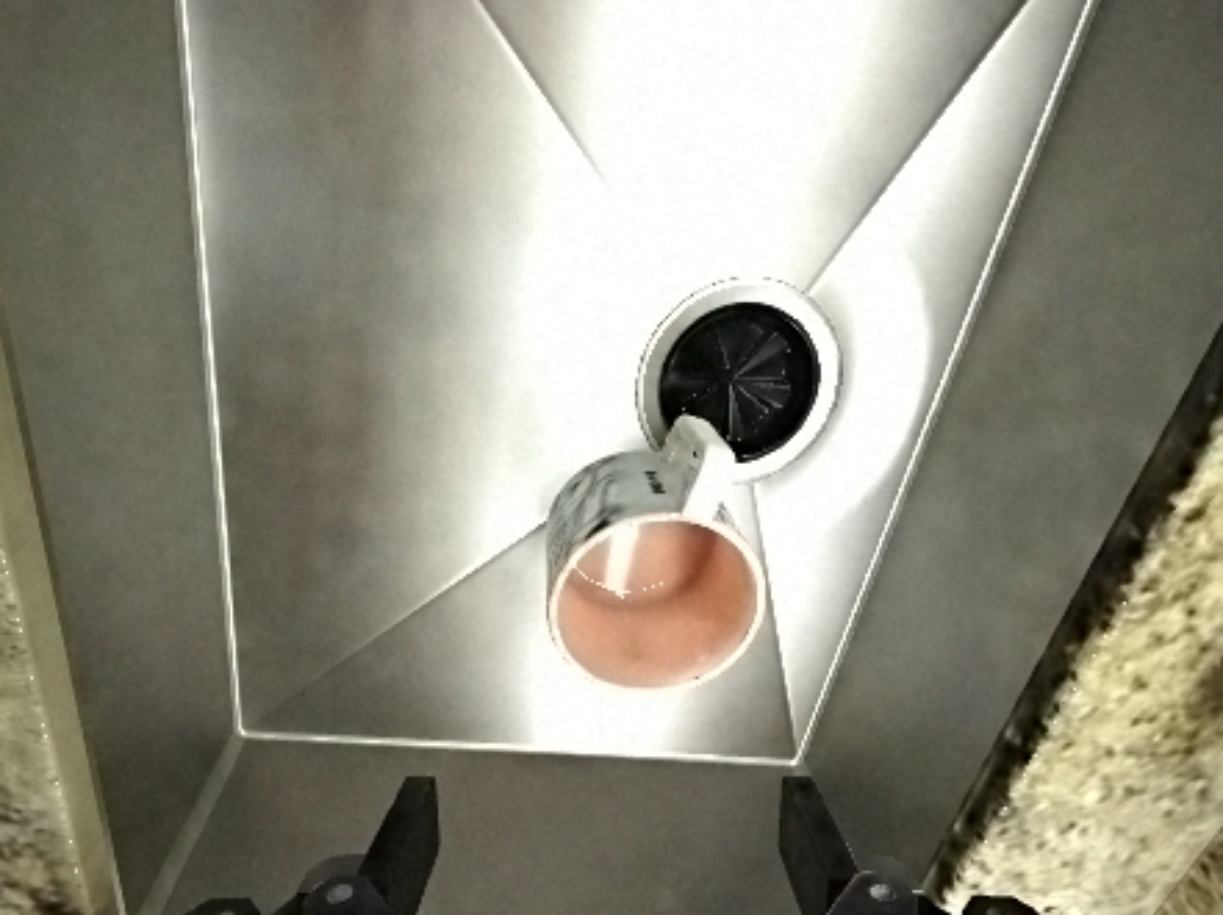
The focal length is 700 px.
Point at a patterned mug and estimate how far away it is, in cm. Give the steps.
Location: (664, 625)
Endpoints: (620, 452), (676, 689)
Apparent size = sqrt((676 - 620)^2 + (689 - 452)^2) = 244 px
Actual size: about 12.5 cm
Distance = focal length * actual size / apparent size = 700 * 12.5 / 244 = 35.9 cm
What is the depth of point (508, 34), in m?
0.295
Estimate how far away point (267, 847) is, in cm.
37.5
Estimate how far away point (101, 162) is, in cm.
23.7
